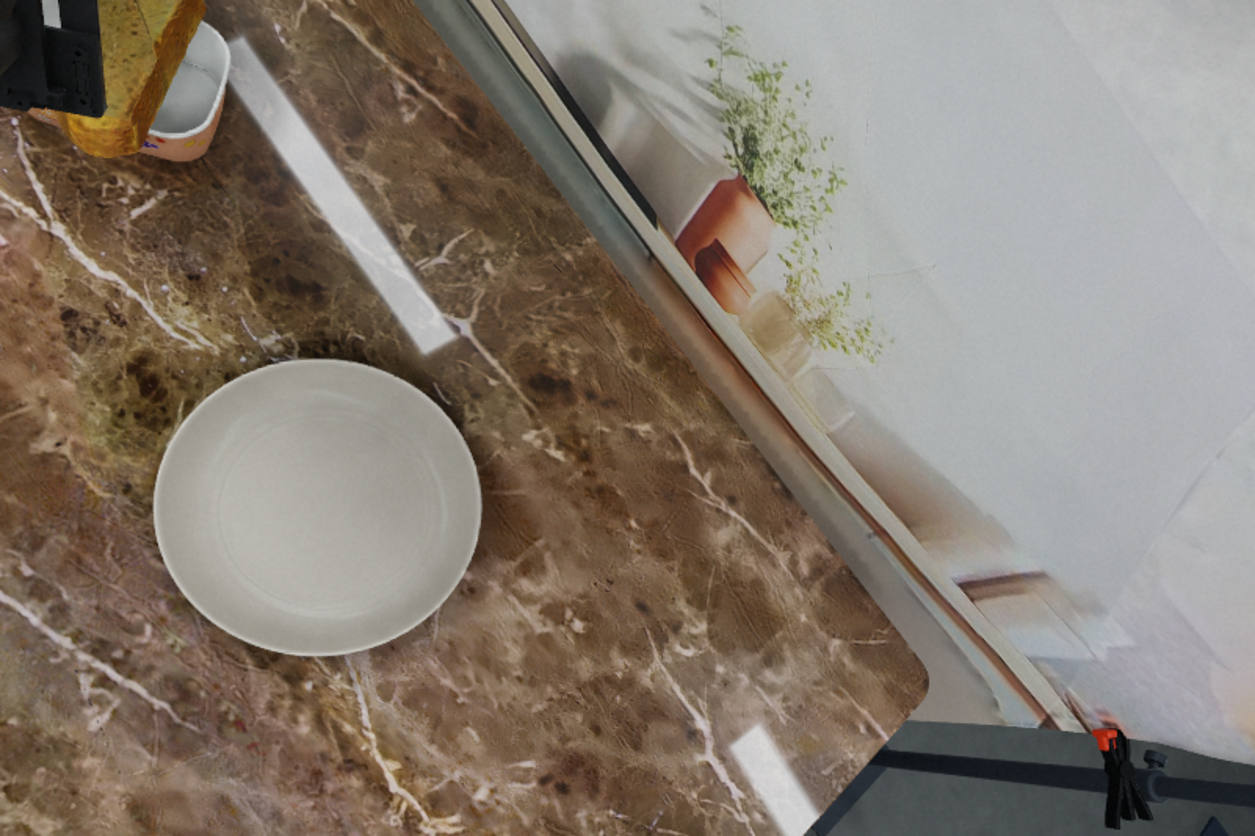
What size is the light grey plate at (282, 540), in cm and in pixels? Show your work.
Actual size ≈ 25.1 cm
Edges: (318, 358), (318, 655)
Apparent size = 655 - 358 = 297 px
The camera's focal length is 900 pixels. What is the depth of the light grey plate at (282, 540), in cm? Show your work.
Distance from the camera = focal length · actual size / apparent size = 900 · 25.1 / 297 = 76.1 cm
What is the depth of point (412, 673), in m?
0.773
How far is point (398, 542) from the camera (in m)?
0.785
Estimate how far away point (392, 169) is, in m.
0.861
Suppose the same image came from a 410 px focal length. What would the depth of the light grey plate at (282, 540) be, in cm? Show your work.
Distance from the camera = focal length · actual size / apparent size = 410 · 25.1 / 297 = 34.6 cm
